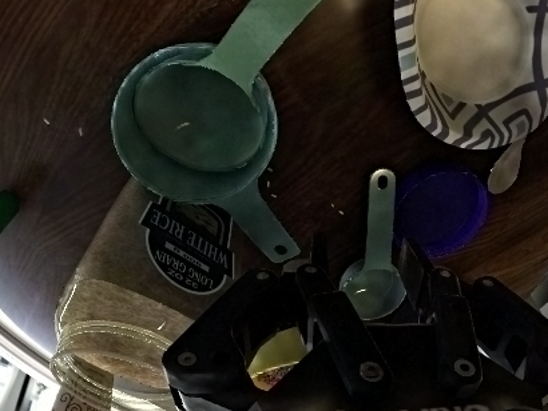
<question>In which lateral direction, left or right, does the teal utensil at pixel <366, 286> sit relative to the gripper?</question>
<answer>right</answer>
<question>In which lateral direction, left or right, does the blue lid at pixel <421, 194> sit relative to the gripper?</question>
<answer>right</answer>
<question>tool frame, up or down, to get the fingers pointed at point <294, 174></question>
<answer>up</answer>
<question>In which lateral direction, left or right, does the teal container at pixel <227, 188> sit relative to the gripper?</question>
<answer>left</answer>
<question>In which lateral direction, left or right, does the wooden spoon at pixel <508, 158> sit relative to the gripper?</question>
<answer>right</answer>
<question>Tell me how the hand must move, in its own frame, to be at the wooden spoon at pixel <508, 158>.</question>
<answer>right by 5.7 inches / up by 1.7 inches / forward by 3.9 inches</answer>
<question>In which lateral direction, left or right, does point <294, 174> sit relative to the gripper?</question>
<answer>left</answer>
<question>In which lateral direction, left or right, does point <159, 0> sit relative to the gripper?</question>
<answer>left</answer>
